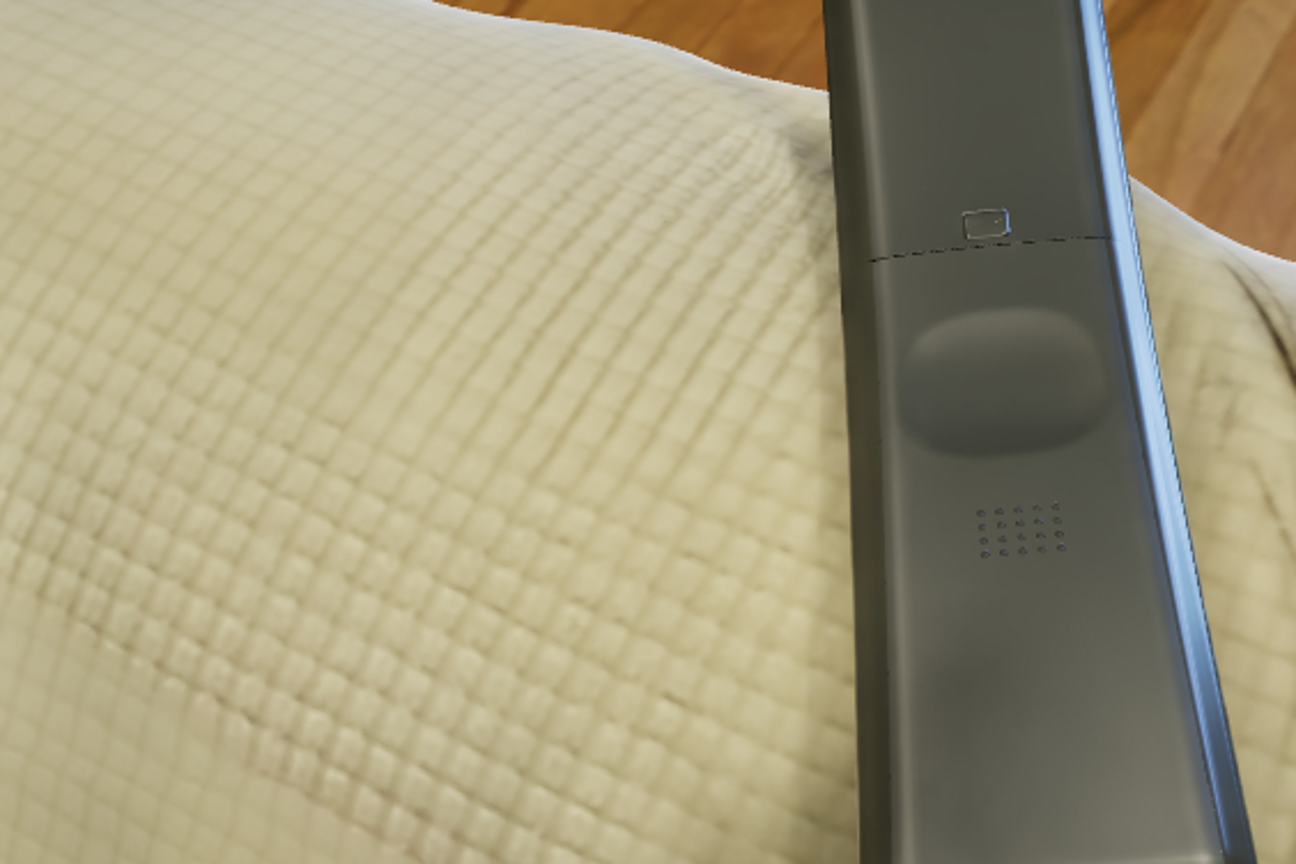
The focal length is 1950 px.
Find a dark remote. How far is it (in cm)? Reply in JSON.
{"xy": [970, 35], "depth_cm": 32.9}
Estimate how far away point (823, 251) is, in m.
0.334
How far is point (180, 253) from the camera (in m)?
0.343
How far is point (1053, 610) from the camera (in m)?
0.253
